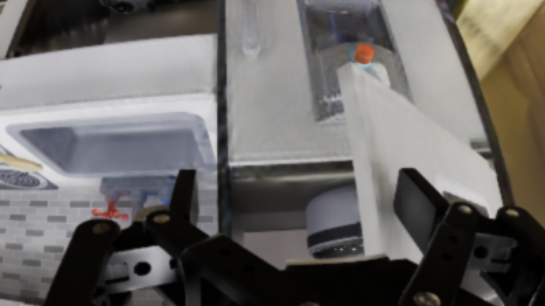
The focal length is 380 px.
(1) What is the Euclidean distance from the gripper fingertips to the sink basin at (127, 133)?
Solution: About 44.6cm
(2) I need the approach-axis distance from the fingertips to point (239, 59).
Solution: About 24.4cm
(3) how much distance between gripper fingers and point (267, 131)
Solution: About 18.7cm
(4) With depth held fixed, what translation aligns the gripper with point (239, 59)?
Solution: Left: 2.0cm, up: 2.2cm
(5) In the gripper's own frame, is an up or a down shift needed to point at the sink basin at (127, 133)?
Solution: Down
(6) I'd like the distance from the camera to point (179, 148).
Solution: About 55.5cm
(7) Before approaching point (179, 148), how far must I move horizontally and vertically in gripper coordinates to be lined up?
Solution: Left: 10.6cm, down: 12.3cm
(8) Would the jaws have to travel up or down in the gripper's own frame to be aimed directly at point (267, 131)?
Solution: Down
